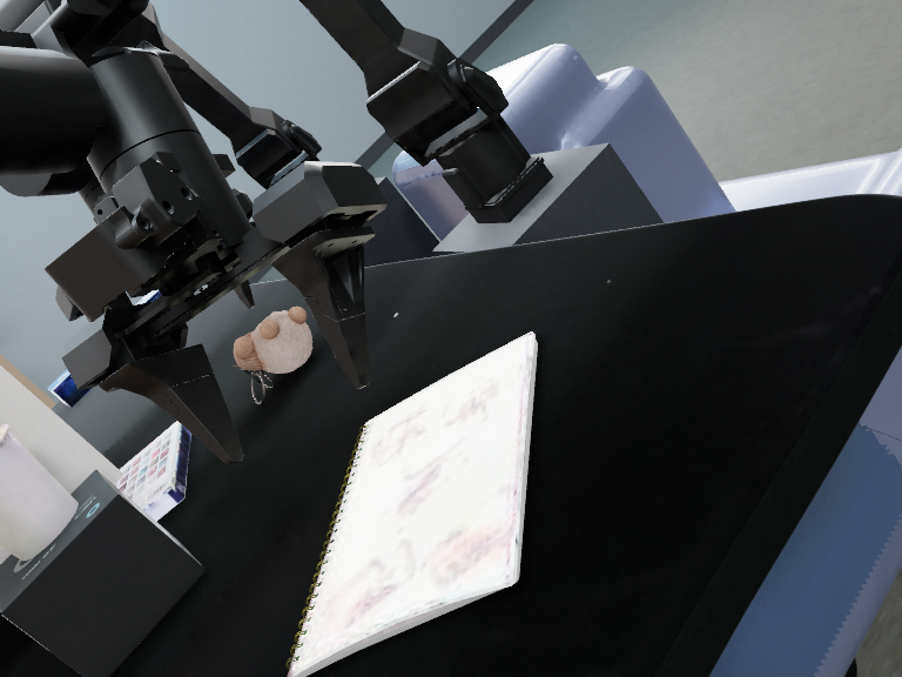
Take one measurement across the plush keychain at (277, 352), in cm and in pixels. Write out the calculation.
True size ≈ 5.2 cm
Endpoints: (255, 329), (293, 370)
Size in pixels = √((293 - 255)² + (370 - 329)²) = 56 px
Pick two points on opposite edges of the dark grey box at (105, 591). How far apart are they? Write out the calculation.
True size ≈ 9.3 cm
Endpoints: (51, 542), (150, 632)
Size in pixels = √((150 - 51)² + (632 - 542)²) = 134 px
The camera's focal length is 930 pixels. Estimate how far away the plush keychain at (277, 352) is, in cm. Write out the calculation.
Depth = focal length × true size / size in pixels = 930 × 5.2 / 56 = 86.4 cm
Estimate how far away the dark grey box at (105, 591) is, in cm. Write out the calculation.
Depth = focal length × true size / size in pixels = 930 × 9.3 / 134 = 64.5 cm
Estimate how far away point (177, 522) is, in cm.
78.5
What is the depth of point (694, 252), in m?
0.569
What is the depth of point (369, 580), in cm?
51.2
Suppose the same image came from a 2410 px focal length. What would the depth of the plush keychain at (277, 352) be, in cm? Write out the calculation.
Depth = focal length × true size / size in pixels = 2410 × 5.2 / 56 = 223.8 cm
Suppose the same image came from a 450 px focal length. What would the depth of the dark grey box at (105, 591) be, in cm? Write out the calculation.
Depth = focal length × true size / size in pixels = 450 × 9.3 / 134 = 31.2 cm
